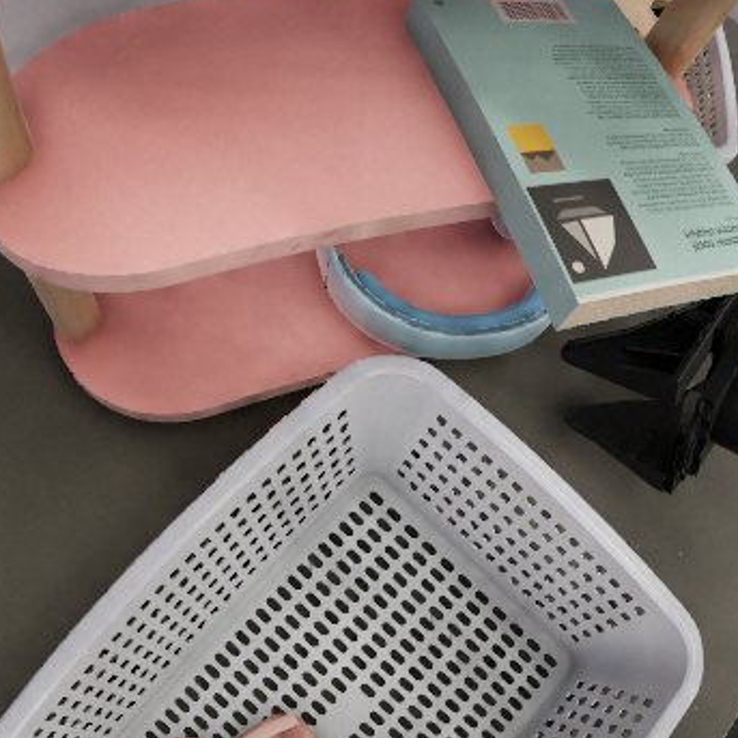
(1) Distance of the grey basket located at [663, 646] from camera < 250 mm?
(a) No
(b) Yes
Solution: a
(2) Judge whether the spot at [605, 399] lies more than 250 mm away from the camera.
(a) Yes
(b) No
Solution: a
(3) Checking: how far is the pale teal book located at [586, 123] from my camera right now?
(a) 636 mm
(b) 315 mm
Solution: b
(4) How far from the camera would you say the spot at [655, 631] is?
(a) 168 mm
(b) 349 mm
Solution: b
(5) How far is the pink tiered shelf located at [203, 304] from me, looking through this camera?
(a) 650 mm
(b) 462 mm
Solution: b
(6) Guess how far the spot at [424, 162] is from the lens.
(a) 1096 mm
(b) 174 mm
(c) 593 mm
(d) 321 mm
Solution: d
(7) How far off is the spot at [203, 358] from whoever took this picture?
(a) 447 mm
(b) 246 mm
(c) 811 mm
(d) 136 mm
Solution: a
